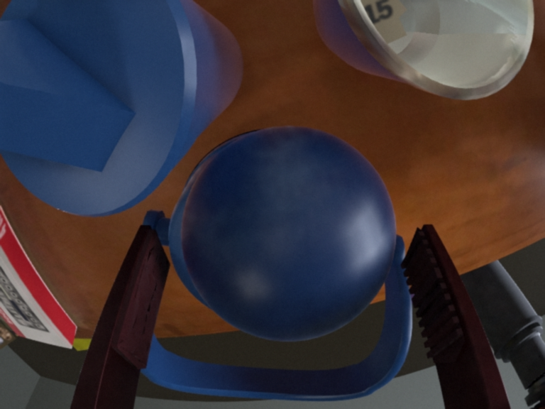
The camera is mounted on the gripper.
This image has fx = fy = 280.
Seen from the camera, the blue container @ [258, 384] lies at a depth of 17.1 cm.
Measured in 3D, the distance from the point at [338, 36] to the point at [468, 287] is 82.7 cm.
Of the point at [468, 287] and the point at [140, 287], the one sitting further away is the point at [468, 287].
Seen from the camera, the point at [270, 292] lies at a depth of 7.3 cm.
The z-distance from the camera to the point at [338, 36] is 8.2 cm.
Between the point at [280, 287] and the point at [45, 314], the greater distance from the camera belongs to the point at [45, 314].
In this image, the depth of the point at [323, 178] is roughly 7.6 cm.
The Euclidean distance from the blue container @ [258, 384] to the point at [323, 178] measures 16.7 cm.
